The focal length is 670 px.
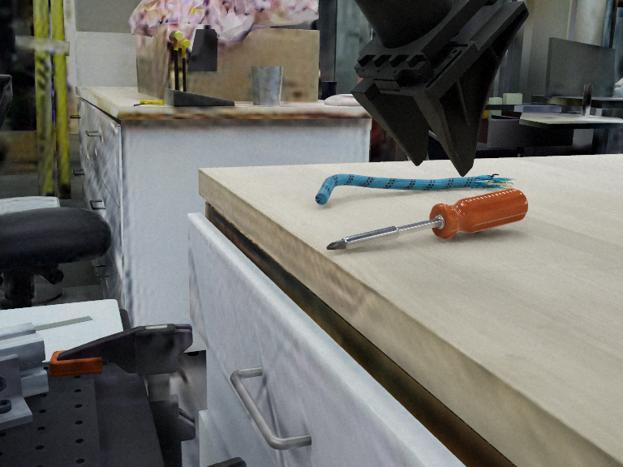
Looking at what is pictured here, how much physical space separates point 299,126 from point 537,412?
189.4 cm

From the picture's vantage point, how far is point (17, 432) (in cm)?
46.9

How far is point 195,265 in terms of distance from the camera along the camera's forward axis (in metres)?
0.82

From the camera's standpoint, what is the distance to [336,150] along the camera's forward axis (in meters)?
2.18

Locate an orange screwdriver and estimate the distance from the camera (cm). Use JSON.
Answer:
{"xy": [466, 219], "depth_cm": 53.0}

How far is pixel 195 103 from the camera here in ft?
6.35

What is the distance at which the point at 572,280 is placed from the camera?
0.44m

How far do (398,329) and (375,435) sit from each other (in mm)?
60

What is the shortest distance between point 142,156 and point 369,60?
157.0 cm

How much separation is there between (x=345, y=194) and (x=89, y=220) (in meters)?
1.65

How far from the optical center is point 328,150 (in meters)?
2.17

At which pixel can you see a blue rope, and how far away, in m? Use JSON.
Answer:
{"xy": [355, 180], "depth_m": 0.694}

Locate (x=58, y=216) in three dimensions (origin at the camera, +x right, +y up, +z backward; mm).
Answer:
(-840, 58, -2221)

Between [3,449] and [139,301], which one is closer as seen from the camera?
[3,449]

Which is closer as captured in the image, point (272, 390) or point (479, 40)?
point (479, 40)

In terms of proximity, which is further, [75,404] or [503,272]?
[75,404]

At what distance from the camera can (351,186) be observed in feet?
2.49

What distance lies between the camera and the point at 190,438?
1.951 feet

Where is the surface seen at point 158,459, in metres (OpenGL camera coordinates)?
(-0.106, -0.156, -0.461)

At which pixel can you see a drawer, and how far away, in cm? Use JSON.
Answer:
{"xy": [279, 340], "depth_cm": 52.2}
